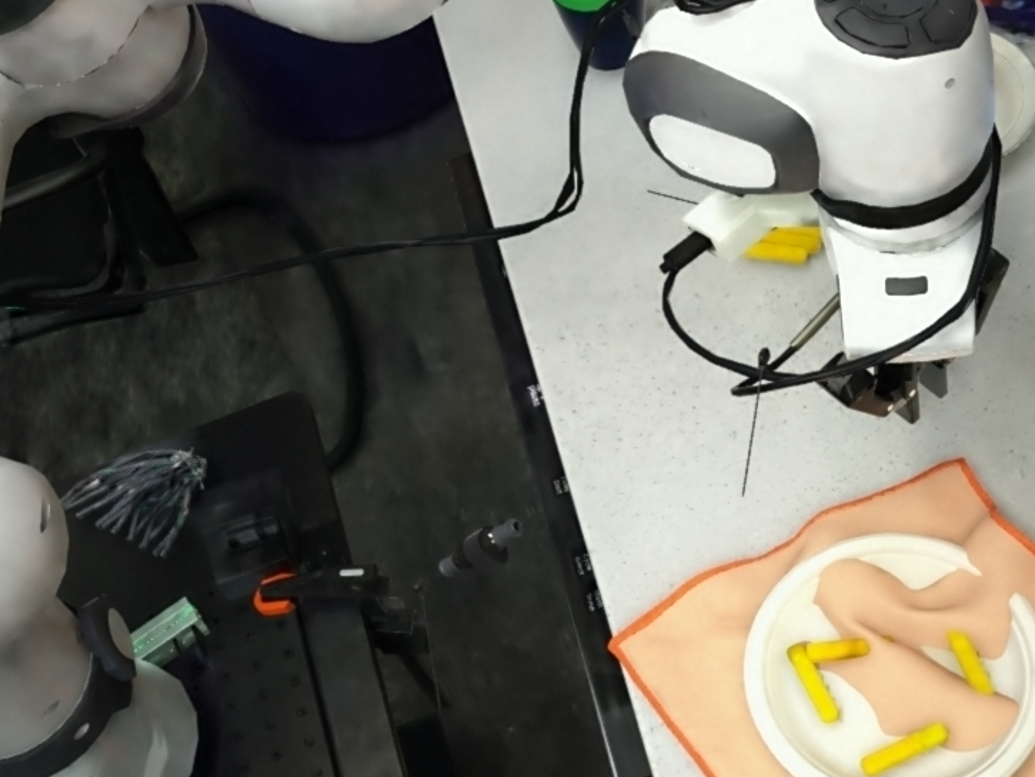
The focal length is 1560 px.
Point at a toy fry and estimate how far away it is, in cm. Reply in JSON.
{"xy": [924, 744], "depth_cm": 90.5}
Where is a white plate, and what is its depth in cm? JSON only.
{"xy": [801, 747], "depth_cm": 92.0}
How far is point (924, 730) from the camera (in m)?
0.91
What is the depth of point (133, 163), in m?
1.89
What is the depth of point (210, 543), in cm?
122.6
